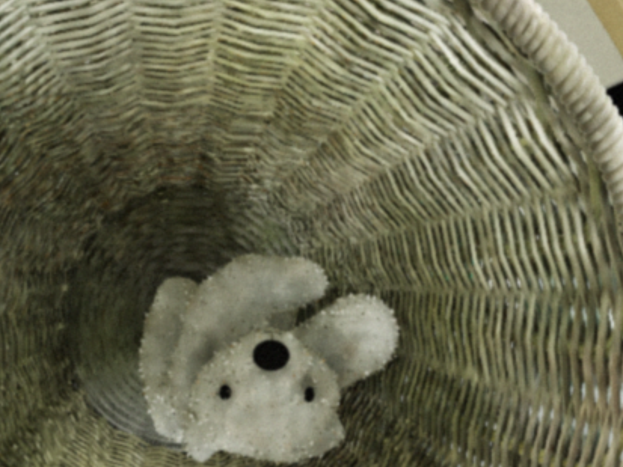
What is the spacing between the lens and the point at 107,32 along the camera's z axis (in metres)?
0.17

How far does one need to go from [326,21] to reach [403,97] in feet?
0.12

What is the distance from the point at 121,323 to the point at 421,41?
284mm

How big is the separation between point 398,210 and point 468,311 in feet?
0.18

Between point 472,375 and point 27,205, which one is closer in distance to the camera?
point 472,375

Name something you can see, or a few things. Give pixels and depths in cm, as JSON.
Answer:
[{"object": "woven basket", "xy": [296, 140], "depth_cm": 25.9}]

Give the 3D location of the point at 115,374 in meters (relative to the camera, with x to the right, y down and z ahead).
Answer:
(-0.137, 0.098, 0.354)

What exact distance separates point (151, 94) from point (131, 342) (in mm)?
198

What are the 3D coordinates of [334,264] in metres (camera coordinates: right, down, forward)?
(0.014, 0.019, 0.336)

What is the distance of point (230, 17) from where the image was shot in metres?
0.18

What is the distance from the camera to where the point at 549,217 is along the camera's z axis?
165 mm

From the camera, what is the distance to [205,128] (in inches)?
10.76

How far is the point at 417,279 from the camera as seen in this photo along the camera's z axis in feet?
0.84

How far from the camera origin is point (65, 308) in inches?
13.63

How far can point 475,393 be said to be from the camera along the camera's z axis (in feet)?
0.72

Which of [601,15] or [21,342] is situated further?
[601,15]

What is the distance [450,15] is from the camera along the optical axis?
14.2 centimetres

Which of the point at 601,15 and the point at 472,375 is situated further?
the point at 601,15
